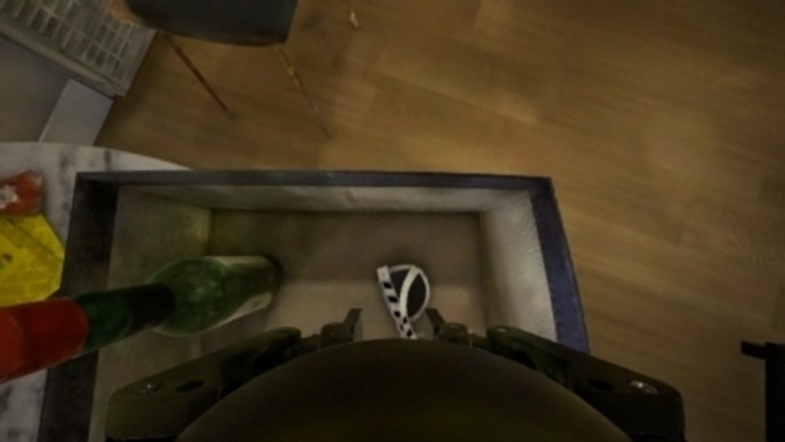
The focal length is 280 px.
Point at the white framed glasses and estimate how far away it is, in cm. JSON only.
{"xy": [397, 284], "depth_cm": 25.4}
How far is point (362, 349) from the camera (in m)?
0.031
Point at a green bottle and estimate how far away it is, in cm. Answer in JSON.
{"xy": [192, 296], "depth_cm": 15.4}
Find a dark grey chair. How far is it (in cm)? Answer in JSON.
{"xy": [184, 22], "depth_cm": 58.9}
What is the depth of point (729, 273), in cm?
99.9
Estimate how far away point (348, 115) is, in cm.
105.6
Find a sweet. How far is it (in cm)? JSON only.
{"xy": [28, 195], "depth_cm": 26.4}
